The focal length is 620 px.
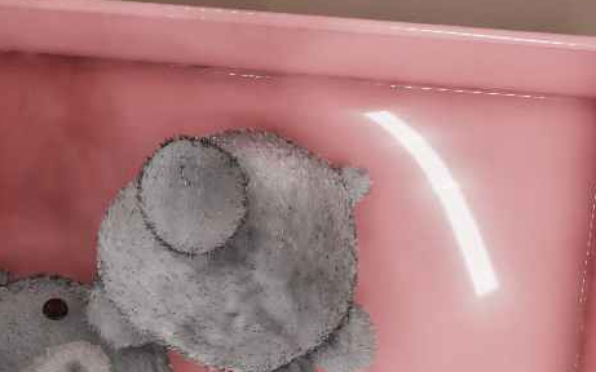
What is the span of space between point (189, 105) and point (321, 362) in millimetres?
119

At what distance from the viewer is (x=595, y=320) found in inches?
10.32

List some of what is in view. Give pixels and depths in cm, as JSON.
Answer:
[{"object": "grey plush toy", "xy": [237, 264], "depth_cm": 19.1}]

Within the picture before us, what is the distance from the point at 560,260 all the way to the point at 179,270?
0.167 metres

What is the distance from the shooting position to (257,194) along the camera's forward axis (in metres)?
0.196

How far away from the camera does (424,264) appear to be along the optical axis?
10.63 inches

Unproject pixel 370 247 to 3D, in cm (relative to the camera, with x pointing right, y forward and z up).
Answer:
(3.1, 27.0, -2.6)

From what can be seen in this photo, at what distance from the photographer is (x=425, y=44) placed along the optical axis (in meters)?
0.175

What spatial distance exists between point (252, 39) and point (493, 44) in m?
0.070

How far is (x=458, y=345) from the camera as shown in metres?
0.274

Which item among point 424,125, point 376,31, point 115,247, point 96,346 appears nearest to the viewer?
point 376,31

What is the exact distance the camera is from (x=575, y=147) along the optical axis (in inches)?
10.34

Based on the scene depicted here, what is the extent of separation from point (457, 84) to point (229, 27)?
116 mm

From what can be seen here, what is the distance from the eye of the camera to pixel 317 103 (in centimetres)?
26.4

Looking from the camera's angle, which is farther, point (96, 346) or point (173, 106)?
point (173, 106)

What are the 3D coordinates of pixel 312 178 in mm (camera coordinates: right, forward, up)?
(5, 217, 3)

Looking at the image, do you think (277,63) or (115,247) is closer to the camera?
(115,247)

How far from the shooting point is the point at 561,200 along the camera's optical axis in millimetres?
265
